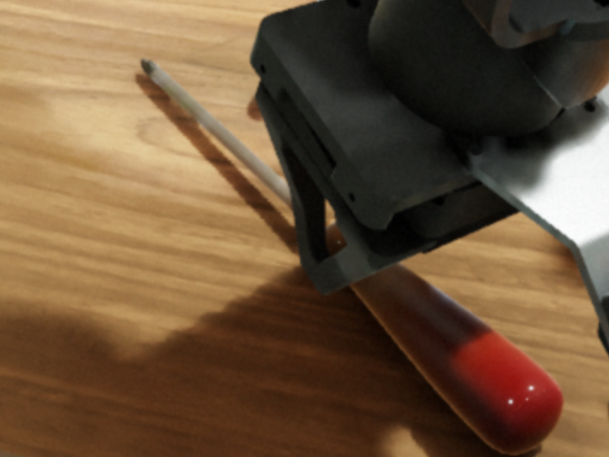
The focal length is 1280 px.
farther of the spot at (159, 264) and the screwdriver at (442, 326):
The spot at (159, 264).
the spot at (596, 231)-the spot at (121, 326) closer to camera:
The spot at (596, 231).
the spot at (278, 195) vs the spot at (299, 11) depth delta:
13.0cm.
